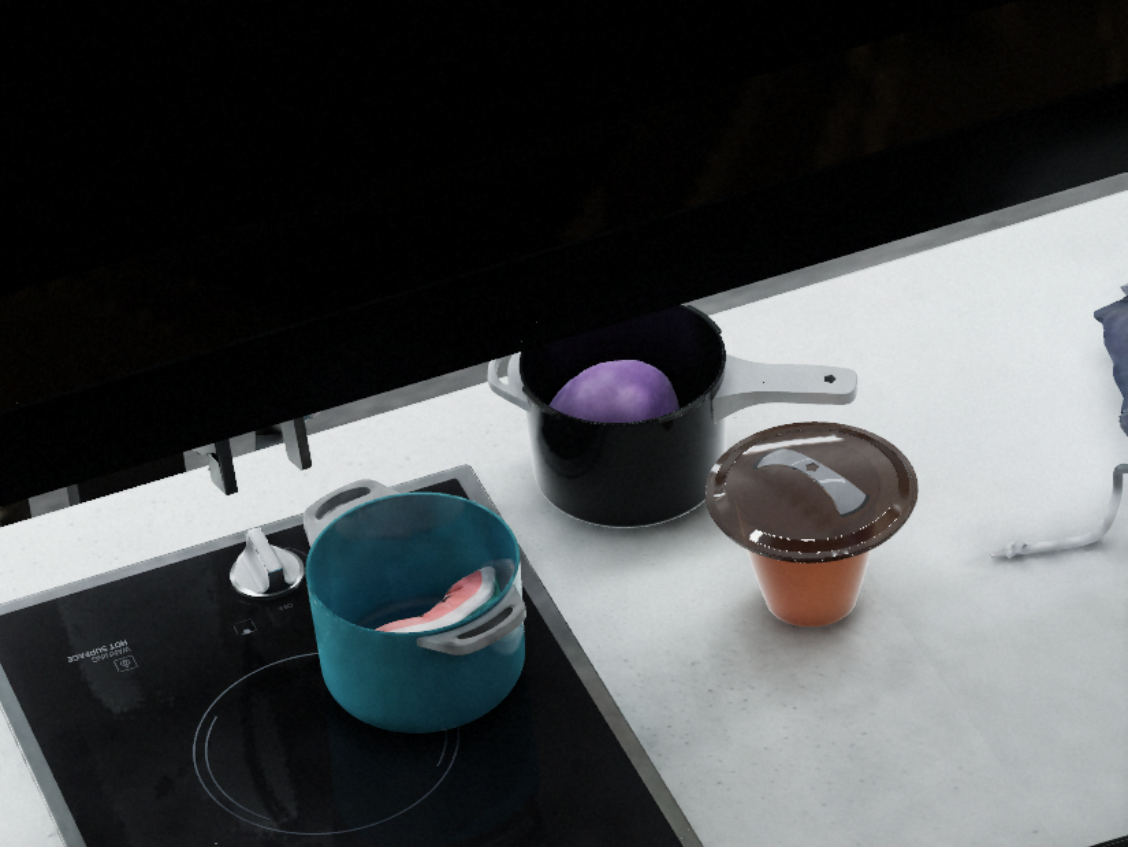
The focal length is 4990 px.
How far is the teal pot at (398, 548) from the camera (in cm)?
277.5
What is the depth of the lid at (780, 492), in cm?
262.4
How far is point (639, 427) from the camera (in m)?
2.700
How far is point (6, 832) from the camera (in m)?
2.621
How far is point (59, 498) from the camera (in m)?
4.210
